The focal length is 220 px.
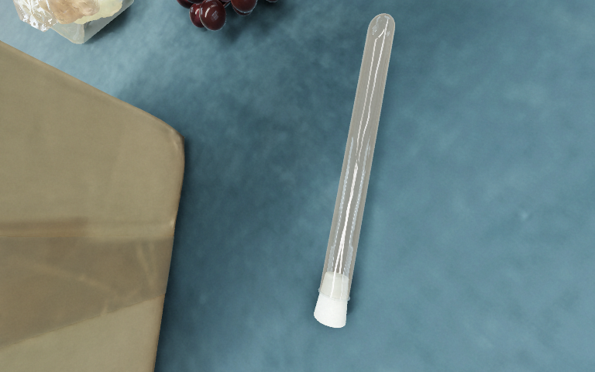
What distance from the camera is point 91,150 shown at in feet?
0.399

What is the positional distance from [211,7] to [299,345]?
0.831 feet

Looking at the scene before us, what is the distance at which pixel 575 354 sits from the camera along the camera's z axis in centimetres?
11.6

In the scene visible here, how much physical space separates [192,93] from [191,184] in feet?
0.277

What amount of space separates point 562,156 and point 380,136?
0.102 metres

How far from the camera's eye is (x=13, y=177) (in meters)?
0.095

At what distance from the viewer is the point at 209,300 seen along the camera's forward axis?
0.167m

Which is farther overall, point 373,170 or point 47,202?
point 373,170

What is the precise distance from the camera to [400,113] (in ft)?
0.510

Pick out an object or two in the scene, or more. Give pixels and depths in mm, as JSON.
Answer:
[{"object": "clear tube", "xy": [369, 72], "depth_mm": 145}]

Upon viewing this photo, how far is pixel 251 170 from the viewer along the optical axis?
6.91 inches

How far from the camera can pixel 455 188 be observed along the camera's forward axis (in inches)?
5.54

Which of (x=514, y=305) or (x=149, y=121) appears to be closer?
(x=514, y=305)

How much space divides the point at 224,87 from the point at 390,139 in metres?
0.145

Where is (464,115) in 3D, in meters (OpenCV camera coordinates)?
(0.110, -0.047, 0.146)

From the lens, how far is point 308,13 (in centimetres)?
18.5

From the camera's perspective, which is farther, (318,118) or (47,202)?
(318,118)

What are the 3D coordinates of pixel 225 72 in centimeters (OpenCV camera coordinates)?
(-6.4, -10.0, 19.6)
